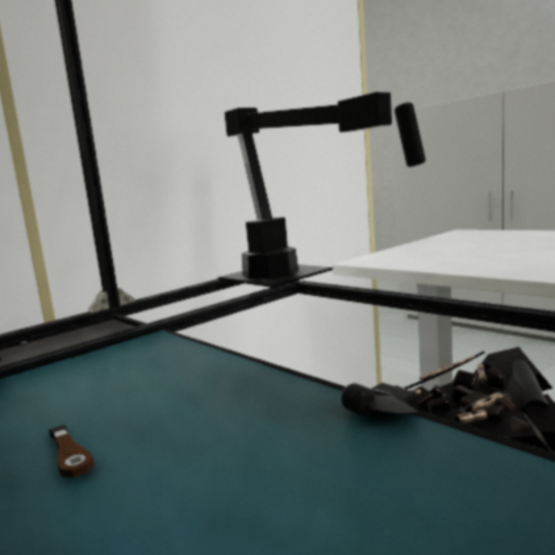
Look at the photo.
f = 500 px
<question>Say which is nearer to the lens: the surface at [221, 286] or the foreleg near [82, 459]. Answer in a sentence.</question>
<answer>Depth-wise, of the surface at [221, 286] and the foreleg near [82, 459], the nearer is the foreleg near [82, 459].</answer>
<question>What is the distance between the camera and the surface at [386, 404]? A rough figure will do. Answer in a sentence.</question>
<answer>Looking through the camera, the surface at [386, 404] is about 42 cm away.</answer>
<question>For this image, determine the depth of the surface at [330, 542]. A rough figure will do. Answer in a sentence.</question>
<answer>From the viewpoint of this photo, the surface at [330, 542] is 28 cm away.</answer>
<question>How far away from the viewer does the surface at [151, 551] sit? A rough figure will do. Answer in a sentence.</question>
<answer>Along the camera's viewing axis, the surface at [151, 551] is 28 cm out.</answer>
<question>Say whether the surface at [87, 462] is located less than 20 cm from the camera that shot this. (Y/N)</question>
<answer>N</answer>
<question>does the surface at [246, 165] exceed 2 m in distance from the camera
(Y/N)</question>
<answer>N</answer>
